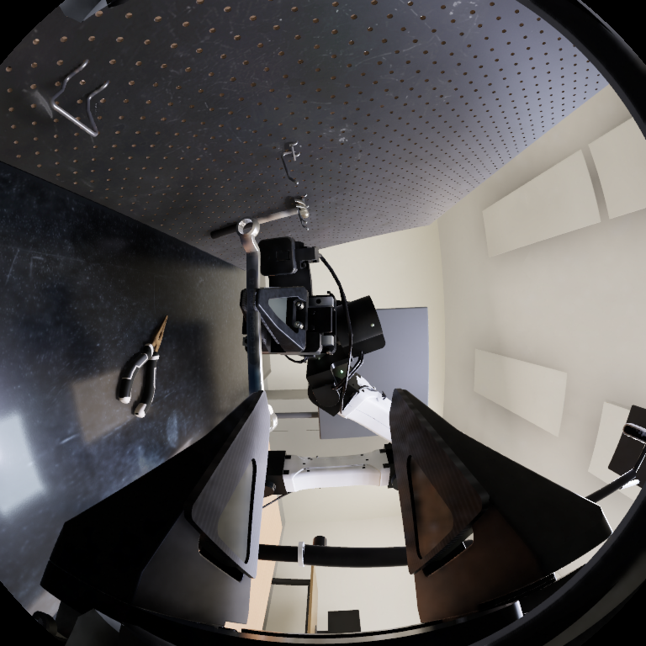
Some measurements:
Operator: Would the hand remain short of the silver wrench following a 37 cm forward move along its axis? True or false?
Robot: False
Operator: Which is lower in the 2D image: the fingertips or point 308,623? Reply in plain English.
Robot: In the 2D image, point 308,623 appears lower than the fingertips.
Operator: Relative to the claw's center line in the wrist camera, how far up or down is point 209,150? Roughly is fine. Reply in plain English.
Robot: To bring the jaws onto point 209,150 vertically in the wrist view, the gripper should travel 12 cm up.
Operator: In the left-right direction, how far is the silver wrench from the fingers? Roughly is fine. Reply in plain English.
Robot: I need to move sideways to line up with the silver wrench, and the move is 6 cm left.
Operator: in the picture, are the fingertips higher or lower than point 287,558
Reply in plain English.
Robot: In the picture, the fingertips appear higher than point 287,558.
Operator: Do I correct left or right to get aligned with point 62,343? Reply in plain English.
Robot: With the gripper as reference, point 62,343 sits to the left.
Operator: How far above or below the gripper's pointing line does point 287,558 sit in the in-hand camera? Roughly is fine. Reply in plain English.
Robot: Looking through the wrist camera, the vertical separation between the gripper's forward line and point 287,558 is 34 cm down.
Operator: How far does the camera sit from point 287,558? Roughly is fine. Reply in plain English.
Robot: By my estimate, point 287,558 is 29 cm from the camera.
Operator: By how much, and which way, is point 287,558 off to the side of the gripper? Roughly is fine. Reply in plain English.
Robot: The sideways correction needed to align the end effector with point 287,558 is 5 cm left.
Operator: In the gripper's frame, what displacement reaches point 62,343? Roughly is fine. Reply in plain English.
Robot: Measured from the fingertips in the end effector's frame, point 62,343 lies 25 cm left, 3 cm down and 9 cm forward.
